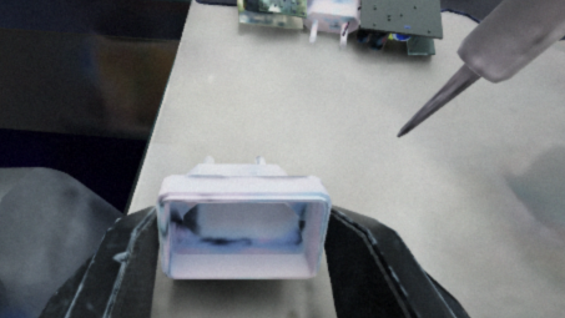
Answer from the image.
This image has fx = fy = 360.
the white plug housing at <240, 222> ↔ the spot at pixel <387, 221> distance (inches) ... 2.6
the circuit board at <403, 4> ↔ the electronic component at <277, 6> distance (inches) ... 3.0
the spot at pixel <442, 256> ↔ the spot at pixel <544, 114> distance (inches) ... 4.9
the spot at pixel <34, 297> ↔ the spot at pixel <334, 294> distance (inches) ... 6.5
